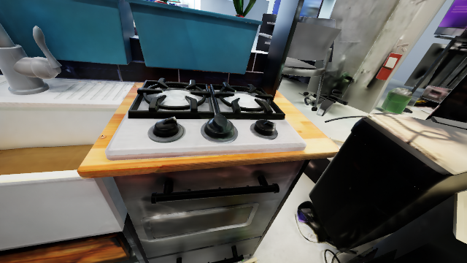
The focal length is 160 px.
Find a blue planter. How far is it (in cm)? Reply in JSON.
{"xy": [220, 34], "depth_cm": 34.5}
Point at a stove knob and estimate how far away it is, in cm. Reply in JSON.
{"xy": [166, 126], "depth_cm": 22.5}
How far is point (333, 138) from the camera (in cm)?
136.1
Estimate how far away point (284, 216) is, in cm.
76.4
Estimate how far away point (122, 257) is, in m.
0.385
